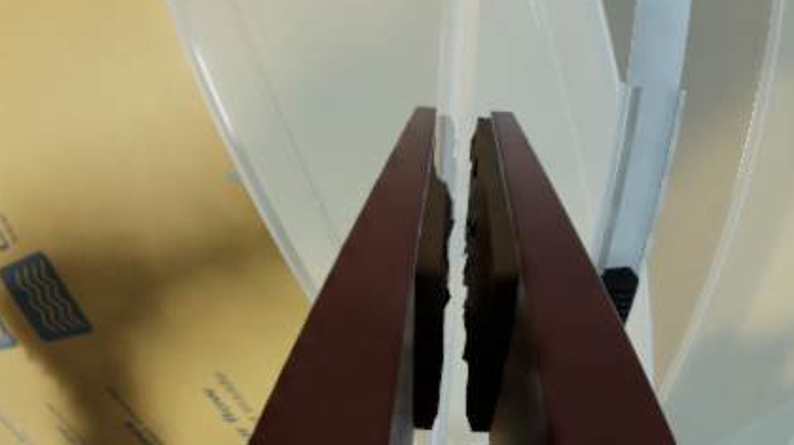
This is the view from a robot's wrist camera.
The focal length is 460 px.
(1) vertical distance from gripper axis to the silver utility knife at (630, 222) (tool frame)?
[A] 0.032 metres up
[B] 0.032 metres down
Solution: B
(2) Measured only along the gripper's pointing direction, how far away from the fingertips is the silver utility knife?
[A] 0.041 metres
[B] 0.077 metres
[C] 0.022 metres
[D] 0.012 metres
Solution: A
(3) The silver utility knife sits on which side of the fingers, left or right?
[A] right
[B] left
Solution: A
